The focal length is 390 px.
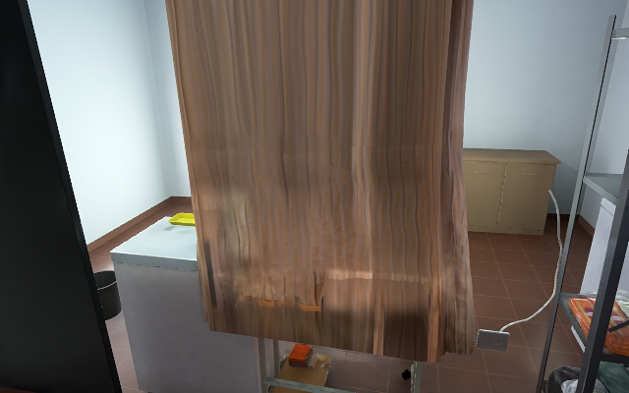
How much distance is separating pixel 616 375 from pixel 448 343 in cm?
76.3

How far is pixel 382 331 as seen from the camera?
160.1 cm

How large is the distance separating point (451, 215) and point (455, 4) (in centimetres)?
73.2

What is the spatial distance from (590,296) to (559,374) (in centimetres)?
39.2

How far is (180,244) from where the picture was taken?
6.442 feet

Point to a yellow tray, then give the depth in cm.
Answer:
[188, 218], 228.3 cm

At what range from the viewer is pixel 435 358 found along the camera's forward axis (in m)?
1.591

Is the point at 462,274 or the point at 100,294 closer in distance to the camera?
the point at 462,274

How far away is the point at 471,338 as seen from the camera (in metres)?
1.631

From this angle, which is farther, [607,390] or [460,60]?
[607,390]

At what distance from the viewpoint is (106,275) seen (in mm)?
2980

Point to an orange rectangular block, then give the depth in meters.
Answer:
(299, 356), 2.178 meters

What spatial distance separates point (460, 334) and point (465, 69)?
1052 millimetres

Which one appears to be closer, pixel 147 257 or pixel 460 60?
pixel 460 60

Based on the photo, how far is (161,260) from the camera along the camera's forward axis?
1.834 meters

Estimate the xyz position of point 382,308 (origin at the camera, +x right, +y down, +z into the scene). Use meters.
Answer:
(0.272, 0.445, 1.564)

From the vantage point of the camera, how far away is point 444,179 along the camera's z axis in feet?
4.786

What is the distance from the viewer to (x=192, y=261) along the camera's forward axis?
1797mm

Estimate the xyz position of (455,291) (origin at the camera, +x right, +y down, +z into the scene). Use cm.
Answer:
(56.6, 38.1, 157.5)
